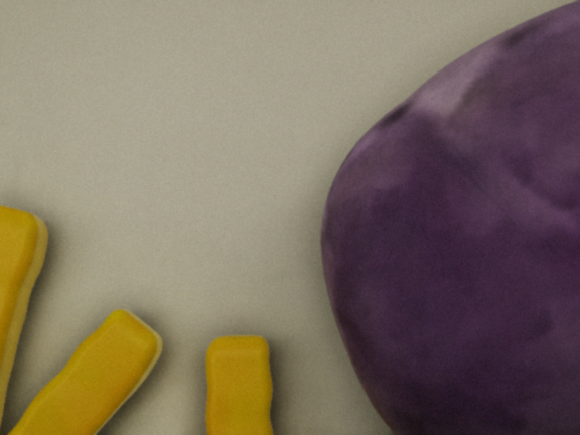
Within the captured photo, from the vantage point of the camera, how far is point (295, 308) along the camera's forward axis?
17.8 cm

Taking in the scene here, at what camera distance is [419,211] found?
0.435 ft

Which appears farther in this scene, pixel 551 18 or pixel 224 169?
pixel 224 169

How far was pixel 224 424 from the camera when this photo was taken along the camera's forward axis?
163 millimetres

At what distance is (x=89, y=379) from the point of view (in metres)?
0.16

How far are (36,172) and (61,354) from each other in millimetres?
36

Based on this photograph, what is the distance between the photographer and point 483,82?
13.9cm

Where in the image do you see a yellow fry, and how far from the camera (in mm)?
(90, 389), 163 mm

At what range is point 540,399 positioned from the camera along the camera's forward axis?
0.12 metres

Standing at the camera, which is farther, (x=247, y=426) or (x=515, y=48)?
(x=247, y=426)

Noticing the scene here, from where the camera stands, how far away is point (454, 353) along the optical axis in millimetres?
125

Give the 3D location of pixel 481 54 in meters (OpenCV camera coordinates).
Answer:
(0.031, -0.026, 0.146)

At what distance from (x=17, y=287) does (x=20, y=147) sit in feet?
0.10

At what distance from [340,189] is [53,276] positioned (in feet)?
0.21

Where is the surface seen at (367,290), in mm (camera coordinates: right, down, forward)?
(12, 11, 137)

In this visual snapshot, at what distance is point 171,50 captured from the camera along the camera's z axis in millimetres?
183
